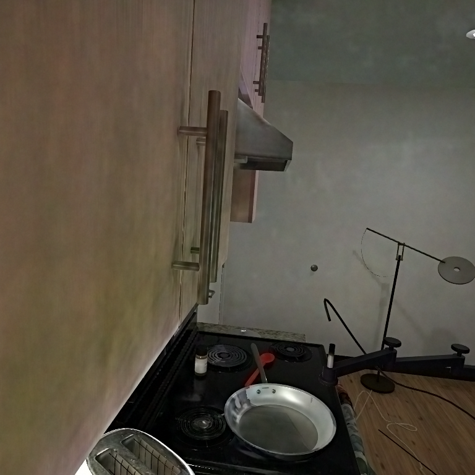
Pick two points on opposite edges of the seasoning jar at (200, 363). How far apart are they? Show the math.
Physical span: about 11.1 cm
Endpoints: (200, 375), (202, 344)
Apparent span = sqrt((202 - 200)^2 + (375 - 344)^2) = 31 px
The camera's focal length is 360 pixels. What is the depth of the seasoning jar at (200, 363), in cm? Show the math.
Distance = focal length * physical span / apparent span = 360 * 11.1 / 31 = 128.9 cm
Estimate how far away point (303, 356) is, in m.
1.53
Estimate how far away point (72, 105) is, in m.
0.17
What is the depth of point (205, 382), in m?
1.28
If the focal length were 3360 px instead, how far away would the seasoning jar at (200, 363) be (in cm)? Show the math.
Distance = focal length * physical span / apparent span = 3360 * 11.1 / 31 = 1203.1 cm
